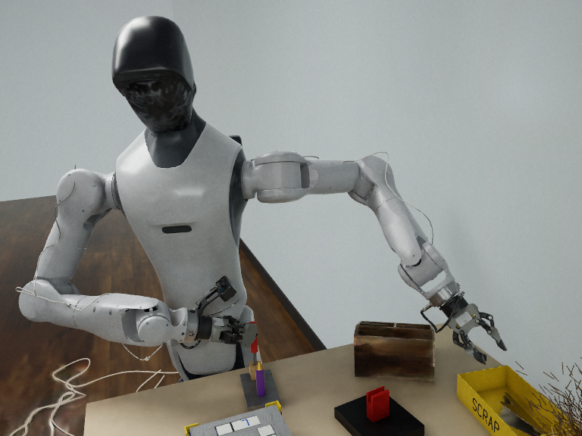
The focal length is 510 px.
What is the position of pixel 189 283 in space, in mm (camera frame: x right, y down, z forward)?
(-257, 166, 1301)

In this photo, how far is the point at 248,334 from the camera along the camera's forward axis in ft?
4.094

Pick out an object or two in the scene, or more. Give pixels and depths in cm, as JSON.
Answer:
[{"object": "panel", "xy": [272, 418], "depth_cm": 105.7}, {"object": "dried brown sprigs", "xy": [576, 429], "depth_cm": 79.9}, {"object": "brown wooden organizer box", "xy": [409, 355], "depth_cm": 125.8}]

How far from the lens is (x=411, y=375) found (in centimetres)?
127.3

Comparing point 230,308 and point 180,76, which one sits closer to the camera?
point 180,76

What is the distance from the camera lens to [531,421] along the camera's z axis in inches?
42.79

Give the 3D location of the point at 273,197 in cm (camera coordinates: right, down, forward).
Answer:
(-4.1, -5.0, 122.6)

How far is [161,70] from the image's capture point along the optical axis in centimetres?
103.3

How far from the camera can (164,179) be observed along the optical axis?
1.172 metres

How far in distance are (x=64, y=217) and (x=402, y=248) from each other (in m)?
0.820

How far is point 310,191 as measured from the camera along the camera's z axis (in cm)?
129.3

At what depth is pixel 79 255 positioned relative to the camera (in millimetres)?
1293

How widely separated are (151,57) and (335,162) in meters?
0.533

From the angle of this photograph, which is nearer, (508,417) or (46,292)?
(508,417)

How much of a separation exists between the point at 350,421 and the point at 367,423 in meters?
0.037

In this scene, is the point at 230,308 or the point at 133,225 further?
the point at 230,308

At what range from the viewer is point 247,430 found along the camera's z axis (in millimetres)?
1025

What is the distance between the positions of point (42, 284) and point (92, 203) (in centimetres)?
23.4
